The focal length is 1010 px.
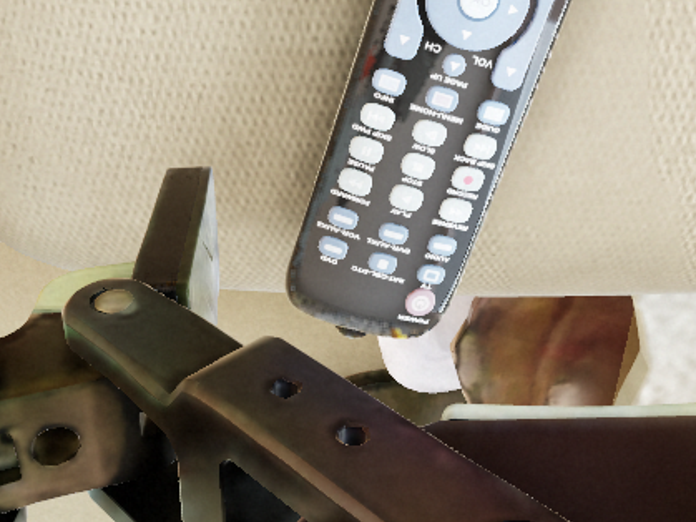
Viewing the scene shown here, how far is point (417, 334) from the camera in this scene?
0.29 meters

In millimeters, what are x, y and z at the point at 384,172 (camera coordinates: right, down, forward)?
(10, -23, 264)

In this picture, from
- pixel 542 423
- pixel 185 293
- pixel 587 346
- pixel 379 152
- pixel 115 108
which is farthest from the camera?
pixel 587 346

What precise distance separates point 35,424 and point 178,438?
0.02m

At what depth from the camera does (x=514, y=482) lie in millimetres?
91

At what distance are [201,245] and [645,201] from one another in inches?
8.17

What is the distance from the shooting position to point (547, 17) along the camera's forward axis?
0.812ft

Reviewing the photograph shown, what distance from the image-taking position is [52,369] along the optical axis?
4.43 inches

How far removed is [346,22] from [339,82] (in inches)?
0.68

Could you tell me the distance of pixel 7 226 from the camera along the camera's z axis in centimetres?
33.0

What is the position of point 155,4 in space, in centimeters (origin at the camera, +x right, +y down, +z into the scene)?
(-5.2, -6.9, 26.9)

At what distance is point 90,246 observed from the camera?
12.92 inches

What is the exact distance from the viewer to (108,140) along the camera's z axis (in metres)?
0.29

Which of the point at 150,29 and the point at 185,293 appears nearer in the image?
the point at 185,293

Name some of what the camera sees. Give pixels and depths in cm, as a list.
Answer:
- black remote control (450,102): 25.4 cm

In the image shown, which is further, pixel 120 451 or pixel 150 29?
pixel 150 29

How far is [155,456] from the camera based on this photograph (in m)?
0.12

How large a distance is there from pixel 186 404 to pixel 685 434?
0.05m
